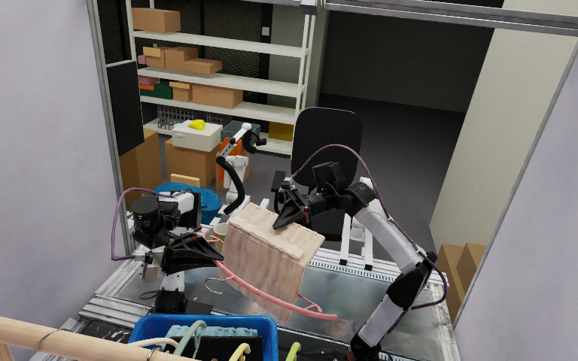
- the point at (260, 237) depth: 836mm.
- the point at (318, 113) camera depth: 2336mm.
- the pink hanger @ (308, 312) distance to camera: 728mm.
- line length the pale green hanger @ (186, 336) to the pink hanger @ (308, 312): 263mm.
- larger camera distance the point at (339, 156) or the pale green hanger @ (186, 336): The point at (339, 156).
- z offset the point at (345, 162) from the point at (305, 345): 1318mm.
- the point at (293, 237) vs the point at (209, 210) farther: The point at (209, 210).
